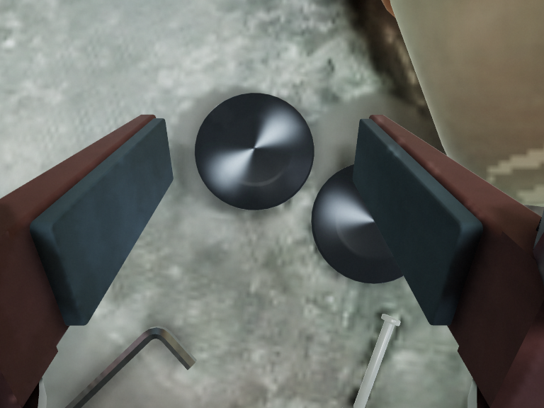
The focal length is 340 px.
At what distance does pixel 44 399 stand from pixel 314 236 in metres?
0.096

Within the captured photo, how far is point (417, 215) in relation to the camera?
0.200 ft

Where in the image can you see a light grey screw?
(369, 376)

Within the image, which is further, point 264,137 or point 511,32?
point 264,137

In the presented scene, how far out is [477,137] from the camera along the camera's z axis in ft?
0.295

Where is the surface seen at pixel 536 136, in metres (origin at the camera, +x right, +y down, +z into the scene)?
(0.056, -0.014, 0.073)

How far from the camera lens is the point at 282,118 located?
13.4 cm

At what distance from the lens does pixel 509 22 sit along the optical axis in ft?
0.230

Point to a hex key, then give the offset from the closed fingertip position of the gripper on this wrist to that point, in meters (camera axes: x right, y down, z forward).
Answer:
(168, 340), offset (-0.035, 0.068, 0.018)

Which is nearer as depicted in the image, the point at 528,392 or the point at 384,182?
the point at 528,392

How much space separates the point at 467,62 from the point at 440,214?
0.053 meters

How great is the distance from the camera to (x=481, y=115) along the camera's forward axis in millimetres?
86

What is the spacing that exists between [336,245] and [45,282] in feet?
0.321

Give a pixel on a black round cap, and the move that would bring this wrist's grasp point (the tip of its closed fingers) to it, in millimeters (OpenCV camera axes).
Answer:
(245, 128), offset (-7, -11, 25)

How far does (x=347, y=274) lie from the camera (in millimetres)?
129

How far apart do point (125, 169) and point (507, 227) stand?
67 millimetres

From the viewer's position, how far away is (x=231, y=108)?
13.4 cm

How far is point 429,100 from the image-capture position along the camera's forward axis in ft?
0.360

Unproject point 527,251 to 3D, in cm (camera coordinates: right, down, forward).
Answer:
(2.9, 0.5, 4.0)

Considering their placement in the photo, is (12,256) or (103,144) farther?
(103,144)
